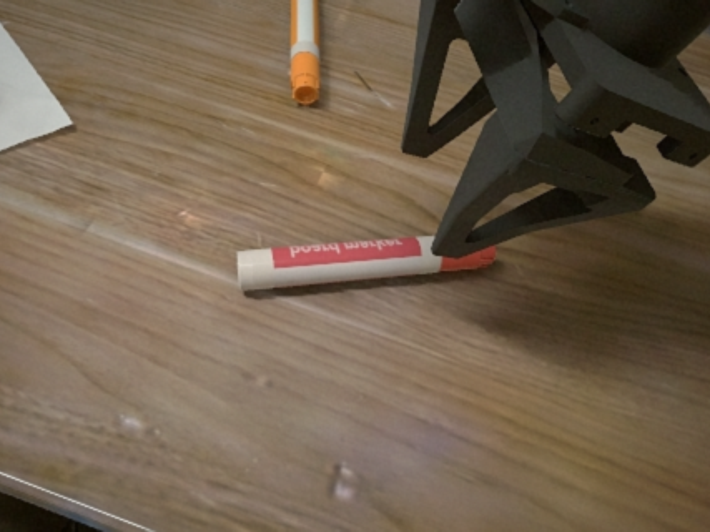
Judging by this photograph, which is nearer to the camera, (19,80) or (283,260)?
(283,260)

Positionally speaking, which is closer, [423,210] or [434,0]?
[434,0]

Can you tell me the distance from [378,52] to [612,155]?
24.1cm

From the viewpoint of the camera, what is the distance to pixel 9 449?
0.213 metres

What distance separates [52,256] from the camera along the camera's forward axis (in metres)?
0.262

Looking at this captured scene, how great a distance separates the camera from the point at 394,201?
0.310 m

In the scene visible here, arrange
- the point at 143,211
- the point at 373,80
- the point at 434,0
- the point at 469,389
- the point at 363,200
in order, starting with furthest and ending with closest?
the point at 373,80
the point at 363,200
the point at 143,211
the point at 469,389
the point at 434,0

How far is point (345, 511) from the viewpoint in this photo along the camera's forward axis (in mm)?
217

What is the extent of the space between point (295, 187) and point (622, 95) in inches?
7.40

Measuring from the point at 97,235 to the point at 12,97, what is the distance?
0.107 meters

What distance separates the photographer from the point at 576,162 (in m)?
0.168

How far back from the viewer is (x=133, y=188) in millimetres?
290

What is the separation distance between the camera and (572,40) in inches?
5.99

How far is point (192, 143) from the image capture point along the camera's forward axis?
1.028ft

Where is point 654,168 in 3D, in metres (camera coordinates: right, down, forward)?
(0.186, -0.061, 0.356)

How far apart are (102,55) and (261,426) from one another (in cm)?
24.8

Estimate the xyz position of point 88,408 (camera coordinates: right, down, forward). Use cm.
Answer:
(-10.4, 5.5, 22.6)
